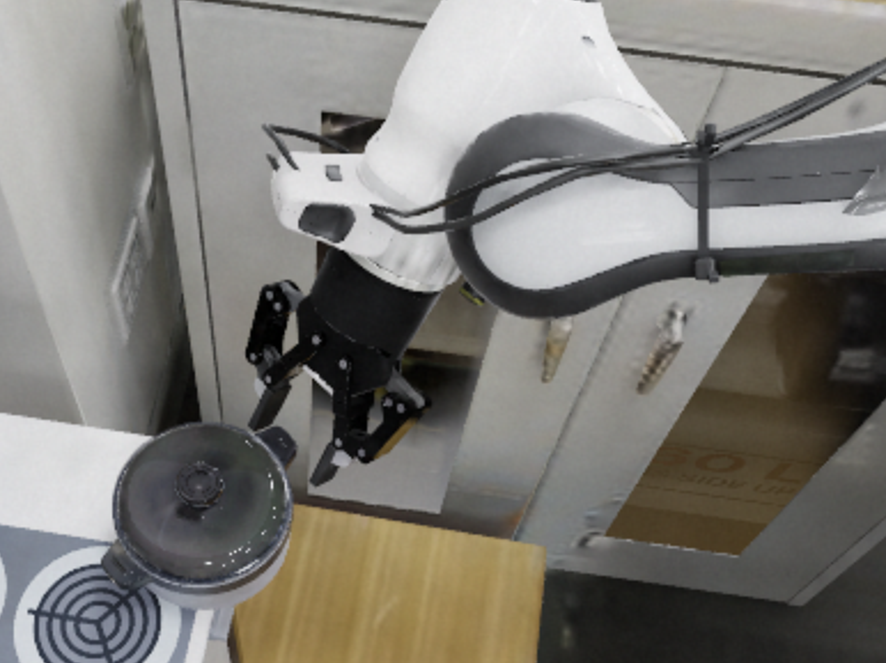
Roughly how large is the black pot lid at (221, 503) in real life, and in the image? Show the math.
Real size ≈ 12.1 cm
Opposite edges: (113, 503), (291, 503)
Size in pixels = 291 − 113 = 178 px
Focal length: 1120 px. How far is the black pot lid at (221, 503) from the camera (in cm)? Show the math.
Distance from the camera = focal length × real size ÷ size in pixels = 1120 × 12.1 ÷ 178 = 76.1 cm
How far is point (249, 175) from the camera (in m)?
1.036
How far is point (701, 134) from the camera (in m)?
0.500
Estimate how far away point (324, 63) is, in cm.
90.3
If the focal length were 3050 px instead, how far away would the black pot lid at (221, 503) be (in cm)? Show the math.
Distance from the camera = focal length × real size ÷ size in pixels = 3050 × 12.1 ÷ 178 = 207.3 cm
